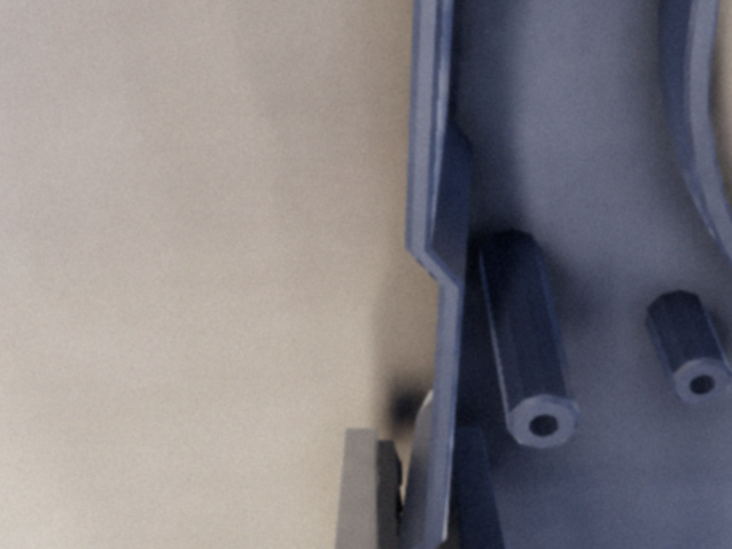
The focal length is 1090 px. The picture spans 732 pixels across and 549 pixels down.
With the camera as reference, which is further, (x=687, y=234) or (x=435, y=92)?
(x=687, y=234)

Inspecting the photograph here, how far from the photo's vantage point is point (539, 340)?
0.371 feet

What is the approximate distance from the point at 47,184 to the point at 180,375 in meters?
0.033

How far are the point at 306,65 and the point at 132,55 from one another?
19 millimetres

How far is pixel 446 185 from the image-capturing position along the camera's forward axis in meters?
0.108

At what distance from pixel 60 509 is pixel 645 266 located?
9.0 cm

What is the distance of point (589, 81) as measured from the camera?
120 millimetres

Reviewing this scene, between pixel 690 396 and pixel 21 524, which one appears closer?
pixel 690 396

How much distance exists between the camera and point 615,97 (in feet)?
0.398

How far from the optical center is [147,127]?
0.415 feet

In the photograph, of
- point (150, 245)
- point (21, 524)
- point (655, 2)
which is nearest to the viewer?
point (655, 2)

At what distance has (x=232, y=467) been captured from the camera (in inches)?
6.24

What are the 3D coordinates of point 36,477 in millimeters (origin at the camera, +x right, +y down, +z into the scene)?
(-47, 29, 156)

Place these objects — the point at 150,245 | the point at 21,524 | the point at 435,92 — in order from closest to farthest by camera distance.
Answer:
1. the point at 435,92
2. the point at 150,245
3. the point at 21,524

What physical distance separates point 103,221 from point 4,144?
0.049 ft

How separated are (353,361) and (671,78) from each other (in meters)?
0.058

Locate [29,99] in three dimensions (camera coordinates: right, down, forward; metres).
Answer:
(-0.038, -0.020, 0.123)

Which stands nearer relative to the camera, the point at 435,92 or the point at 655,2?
the point at 435,92

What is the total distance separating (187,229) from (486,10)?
0.046 metres

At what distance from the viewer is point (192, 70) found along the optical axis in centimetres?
12.3

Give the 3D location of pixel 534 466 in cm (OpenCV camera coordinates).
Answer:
(2.3, 2.6, 15.1)

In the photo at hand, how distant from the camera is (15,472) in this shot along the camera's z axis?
155 mm

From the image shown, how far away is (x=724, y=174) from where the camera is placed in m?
0.138
